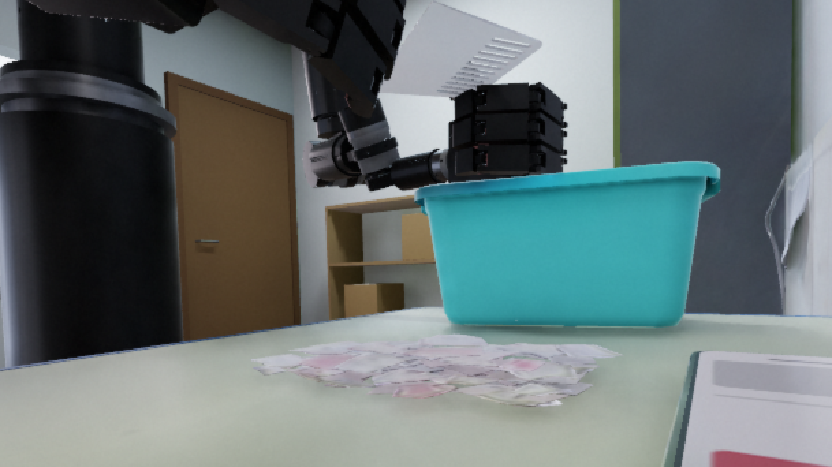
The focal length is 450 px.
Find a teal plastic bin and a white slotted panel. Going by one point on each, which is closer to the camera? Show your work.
Teal plastic bin: pixel (545, 239), depth ≈ 31.5 cm
White slotted panel: pixel (426, 49), depth ≈ 40.4 cm
Comparison: 31.5 < 40.4
Closer to the camera: teal plastic bin
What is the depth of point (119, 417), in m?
0.14
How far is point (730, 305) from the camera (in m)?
1.12
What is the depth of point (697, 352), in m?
0.18
